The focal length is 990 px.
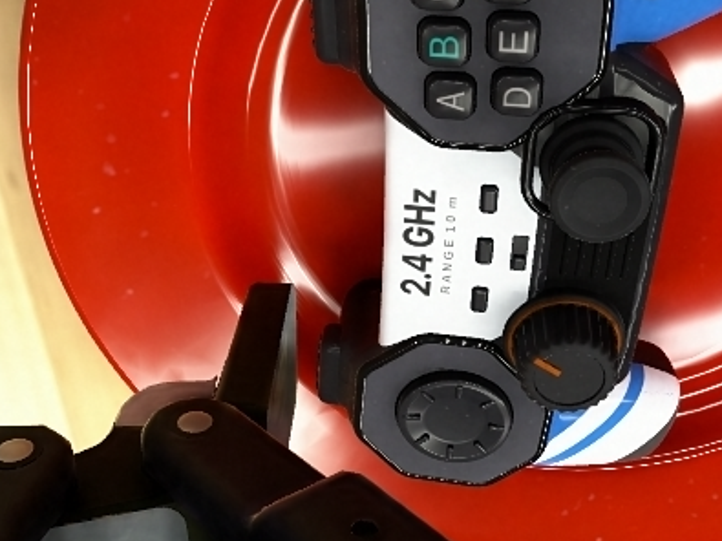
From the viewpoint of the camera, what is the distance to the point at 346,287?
25.8cm

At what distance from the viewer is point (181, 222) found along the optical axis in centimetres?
23.1

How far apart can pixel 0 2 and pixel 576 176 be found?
0.135 meters

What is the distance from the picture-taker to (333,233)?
0.248 m

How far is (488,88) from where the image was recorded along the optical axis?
18.1cm

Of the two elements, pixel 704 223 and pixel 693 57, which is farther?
pixel 704 223

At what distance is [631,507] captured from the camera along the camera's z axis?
0.279 m

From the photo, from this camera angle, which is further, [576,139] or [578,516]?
[578,516]

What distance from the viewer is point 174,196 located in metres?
0.227

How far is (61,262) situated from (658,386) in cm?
14.7

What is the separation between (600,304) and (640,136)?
0.039 metres

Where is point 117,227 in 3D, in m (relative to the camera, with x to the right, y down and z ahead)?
(-0.056, -0.010, 0.228)

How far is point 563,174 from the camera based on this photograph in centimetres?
17.5

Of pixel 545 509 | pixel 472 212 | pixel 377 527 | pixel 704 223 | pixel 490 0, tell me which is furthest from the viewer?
pixel 545 509

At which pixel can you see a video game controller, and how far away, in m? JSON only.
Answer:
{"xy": [558, 44], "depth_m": 0.174}

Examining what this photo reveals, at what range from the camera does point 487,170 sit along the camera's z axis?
0.193 metres

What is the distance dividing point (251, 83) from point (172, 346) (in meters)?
0.069

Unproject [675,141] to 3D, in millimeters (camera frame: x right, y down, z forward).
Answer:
(60, -25, 187)
